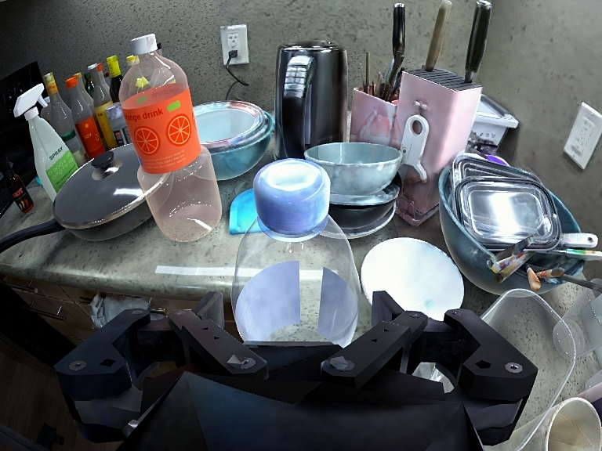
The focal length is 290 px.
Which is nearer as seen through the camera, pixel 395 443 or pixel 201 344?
pixel 395 443

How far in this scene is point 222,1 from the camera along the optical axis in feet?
1.87

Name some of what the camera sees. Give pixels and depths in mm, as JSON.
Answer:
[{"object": "black frying pan", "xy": [121, 222], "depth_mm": 411}, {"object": "spray bottle", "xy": [58, 158], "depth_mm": 464}]

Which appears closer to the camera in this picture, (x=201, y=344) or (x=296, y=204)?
(x=201, y=344)

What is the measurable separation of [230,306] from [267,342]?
40.6 cm

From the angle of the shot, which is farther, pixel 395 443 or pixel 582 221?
pixel 582 221

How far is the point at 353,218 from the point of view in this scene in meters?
0.38

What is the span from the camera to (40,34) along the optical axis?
510 millimetres

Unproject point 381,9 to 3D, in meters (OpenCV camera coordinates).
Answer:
(0.213, -0.573, 0.586)

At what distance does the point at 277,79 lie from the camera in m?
0.47

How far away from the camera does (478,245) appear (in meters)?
0.27

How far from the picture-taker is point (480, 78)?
0.68 meters

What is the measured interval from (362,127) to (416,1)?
478mm

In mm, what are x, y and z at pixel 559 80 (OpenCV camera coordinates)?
(549, -309, 372)

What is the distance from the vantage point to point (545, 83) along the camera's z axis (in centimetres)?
41.6

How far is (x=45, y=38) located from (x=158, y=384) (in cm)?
115.1

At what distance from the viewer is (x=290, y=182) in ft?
0.35

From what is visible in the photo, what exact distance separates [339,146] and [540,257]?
0.40m
